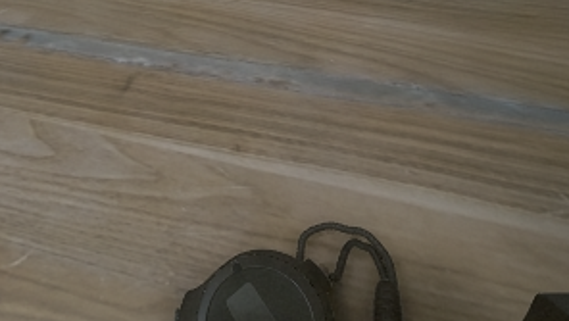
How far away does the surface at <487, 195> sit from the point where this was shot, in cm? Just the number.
21.3

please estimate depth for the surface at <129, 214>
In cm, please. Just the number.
17.8

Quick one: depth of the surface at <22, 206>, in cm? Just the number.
17.1

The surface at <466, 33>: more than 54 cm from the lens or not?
No.

